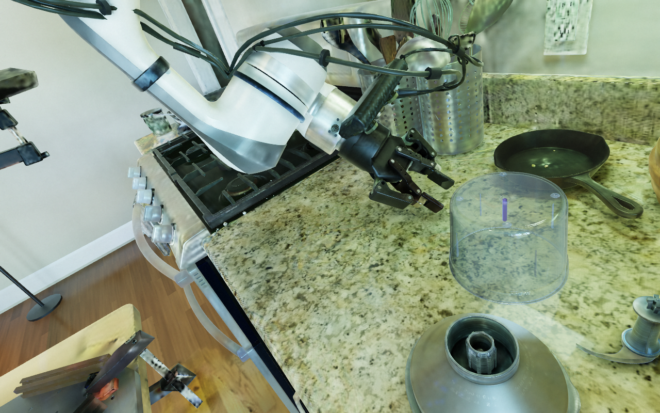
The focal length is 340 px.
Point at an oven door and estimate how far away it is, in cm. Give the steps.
Location: (203, 280)
Edge pixels: (181, 288), (206, 261)
Size in pixels = sqrt((206 - 181)^2 + (288 - 261)^2) = 37 px
True size: about 8.1 cm
Distance = focal length * true size / size in pixels = 340 * 8.1 / 37 = 74.4 cm
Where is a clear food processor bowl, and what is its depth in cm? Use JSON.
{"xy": [499, 260], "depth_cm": 36.2}
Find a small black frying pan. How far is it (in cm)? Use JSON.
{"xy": [553, 159], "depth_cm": 57.4}
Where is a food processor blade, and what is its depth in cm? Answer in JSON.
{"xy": [635, 343], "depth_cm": 30.6}
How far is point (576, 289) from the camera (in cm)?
37.9
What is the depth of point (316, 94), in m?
0.42
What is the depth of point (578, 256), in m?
0.41
